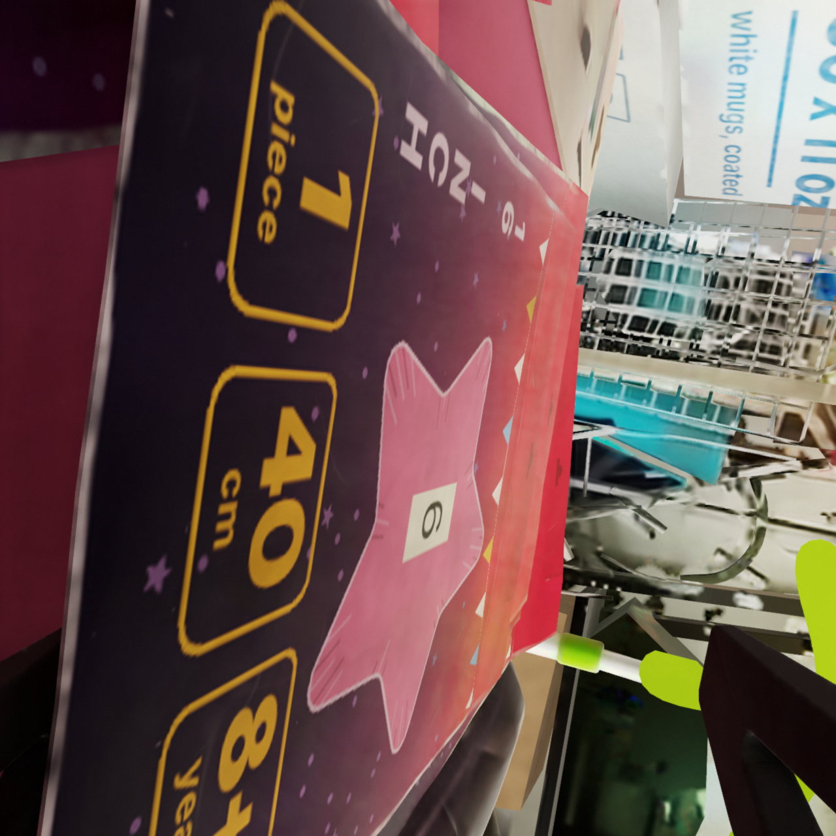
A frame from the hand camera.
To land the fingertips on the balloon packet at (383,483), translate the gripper 0.4 cm to the left, 0.1 cm up and 4.9 cm forward.
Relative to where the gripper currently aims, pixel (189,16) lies 2.2 cm to the left and 8.3 cm up.
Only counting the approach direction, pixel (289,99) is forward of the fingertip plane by 2.4 cm.
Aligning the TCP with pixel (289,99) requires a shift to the left.
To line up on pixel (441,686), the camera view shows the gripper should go down.
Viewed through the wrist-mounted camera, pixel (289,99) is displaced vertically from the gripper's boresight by 7.4 cm up.
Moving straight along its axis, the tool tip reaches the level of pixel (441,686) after 8.3 cm.
